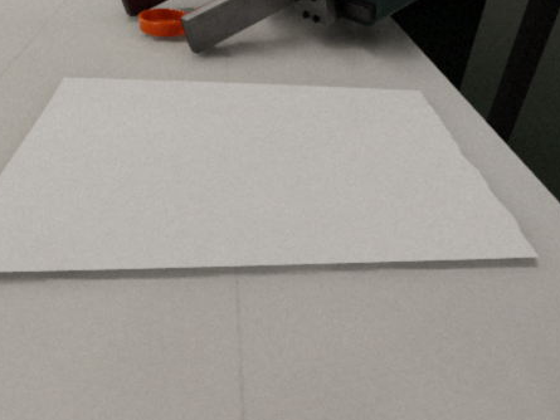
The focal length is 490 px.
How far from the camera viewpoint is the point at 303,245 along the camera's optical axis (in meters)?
0.128

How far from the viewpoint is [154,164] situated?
15.3cm

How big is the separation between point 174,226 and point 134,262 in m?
0.015

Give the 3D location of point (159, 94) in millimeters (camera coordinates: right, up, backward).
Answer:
(-47, 45, -189)

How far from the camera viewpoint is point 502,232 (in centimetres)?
13.8

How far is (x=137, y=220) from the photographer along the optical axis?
0.132m

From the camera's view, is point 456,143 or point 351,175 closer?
point 351,175

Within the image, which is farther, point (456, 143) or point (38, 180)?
point (456, 143)

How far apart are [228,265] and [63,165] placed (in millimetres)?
65

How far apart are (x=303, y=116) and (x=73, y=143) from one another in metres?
0.081

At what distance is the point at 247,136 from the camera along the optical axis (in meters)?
0.170

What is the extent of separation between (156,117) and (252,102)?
3.7 centimetres

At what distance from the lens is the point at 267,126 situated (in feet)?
0.580

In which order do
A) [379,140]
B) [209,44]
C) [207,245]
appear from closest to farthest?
[207,245] < [379,140] < [209,44]

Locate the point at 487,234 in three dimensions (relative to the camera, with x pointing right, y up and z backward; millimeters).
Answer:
(59, -7, -137)

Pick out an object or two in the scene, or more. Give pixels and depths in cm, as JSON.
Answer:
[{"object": "white paper sheet", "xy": [217, 179], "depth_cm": 14.9}, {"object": "orange cap", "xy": [161, 28], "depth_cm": 24.0}]

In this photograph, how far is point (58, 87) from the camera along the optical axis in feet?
0.616

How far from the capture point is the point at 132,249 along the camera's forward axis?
0.124 m
